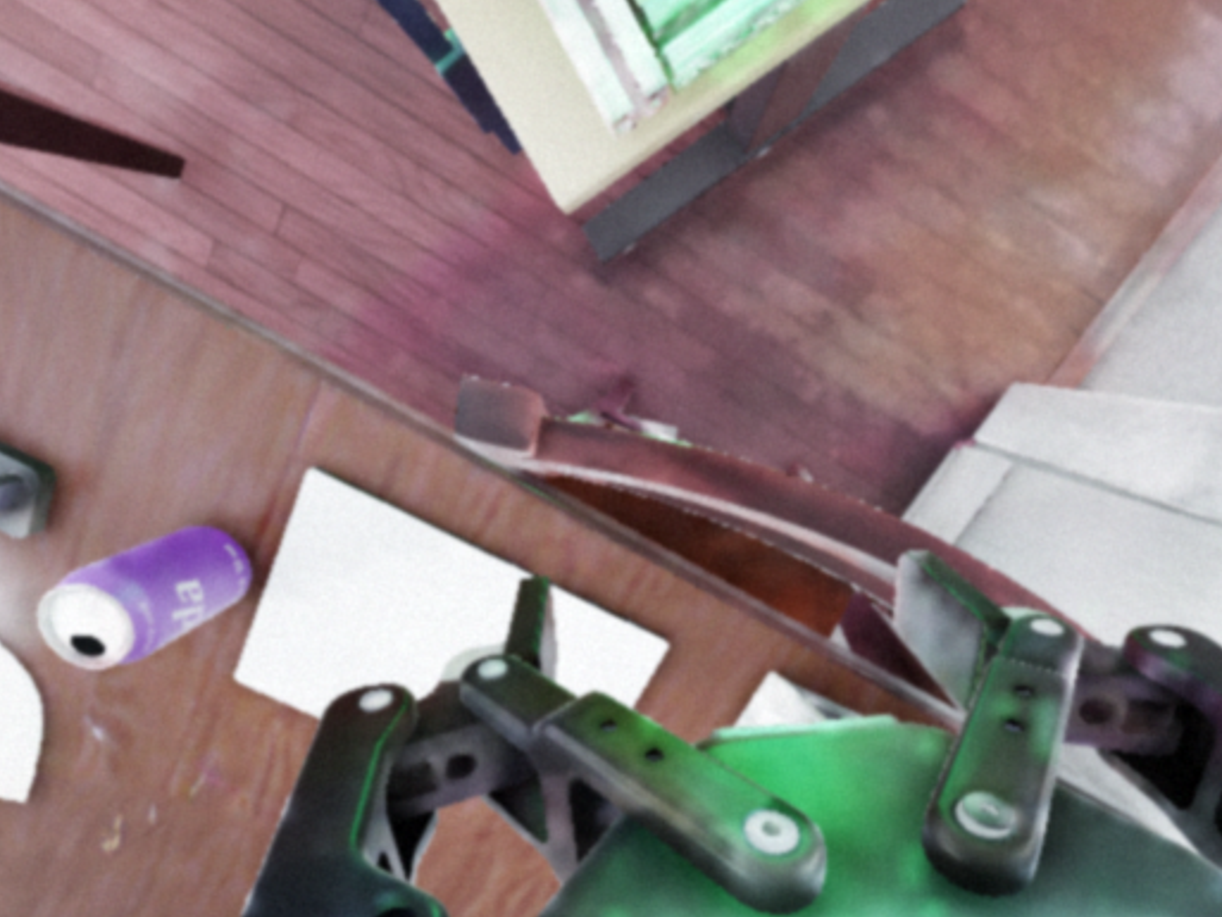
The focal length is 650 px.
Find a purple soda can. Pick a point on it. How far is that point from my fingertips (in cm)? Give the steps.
Where the fingertips would meet: pixel (717, 576), depth ≈ 17.3 cm
Purple soda can: pixel (113, 620), depth ≈ 39.4 cm
Forward = object depth − fingertip depth = 39.4 − 17.3 = 22.1 cm
Right of the fingertips ≈ -34.2 cm
Down from the fingertips ≈ 3.5 cm
Total distance = √(forward² + right² + down²) = √(22.1² + (-34.2)² + 3.5²) = 40.9 cm
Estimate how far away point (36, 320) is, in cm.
45.6
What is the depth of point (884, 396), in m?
1.185
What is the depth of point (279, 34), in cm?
104.3
